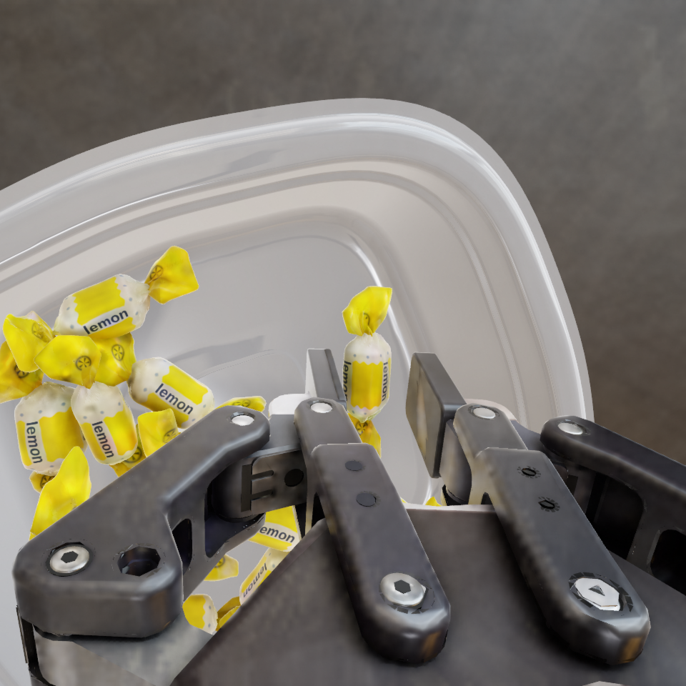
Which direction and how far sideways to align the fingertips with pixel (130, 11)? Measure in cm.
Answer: 6.8 cm to the left.
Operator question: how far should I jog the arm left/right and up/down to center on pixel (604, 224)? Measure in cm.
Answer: 8.6 cm to the right; 4.1 cm up.
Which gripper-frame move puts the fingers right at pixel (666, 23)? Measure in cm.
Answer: 10.2 cm to the right; 10.5 cm up; 5.0 cm forward.
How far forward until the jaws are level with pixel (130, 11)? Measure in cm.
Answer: 2.1 cm.
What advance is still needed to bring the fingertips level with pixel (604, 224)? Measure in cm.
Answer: 3.7 cm.
